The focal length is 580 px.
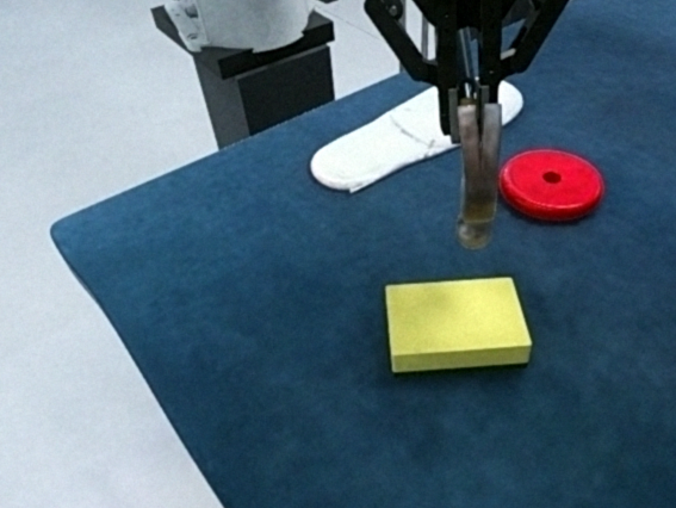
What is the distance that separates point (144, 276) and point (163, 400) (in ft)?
0.430

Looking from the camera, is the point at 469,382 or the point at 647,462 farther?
the point at 469,382

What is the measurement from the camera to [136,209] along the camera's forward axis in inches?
22.63

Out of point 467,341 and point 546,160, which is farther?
point 546,160

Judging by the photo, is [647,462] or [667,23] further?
[667,23]

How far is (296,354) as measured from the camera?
1.418ft

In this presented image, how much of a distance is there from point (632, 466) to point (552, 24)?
0.281 metres

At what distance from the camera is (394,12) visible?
1.191ft

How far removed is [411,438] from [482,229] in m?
0.146

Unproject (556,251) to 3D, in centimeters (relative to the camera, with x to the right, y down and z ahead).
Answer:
(18.9, -0.3, 48.6)

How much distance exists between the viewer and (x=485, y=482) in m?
0.346

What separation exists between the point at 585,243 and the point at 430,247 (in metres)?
0.135

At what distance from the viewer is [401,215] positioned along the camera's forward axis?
53.7cm

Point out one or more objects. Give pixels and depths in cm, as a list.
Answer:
- white shoe insole (377, 159): 59.1 cm
- red round disc (533, 190): 52.3 cm
- yellow sponge (434, 311): 41.5 cm

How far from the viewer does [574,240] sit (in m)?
0.494

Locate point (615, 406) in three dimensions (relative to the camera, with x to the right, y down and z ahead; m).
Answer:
(0.190, 0.104, 0.374)

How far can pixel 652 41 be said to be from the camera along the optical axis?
751 mm

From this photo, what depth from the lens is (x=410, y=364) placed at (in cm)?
39.8
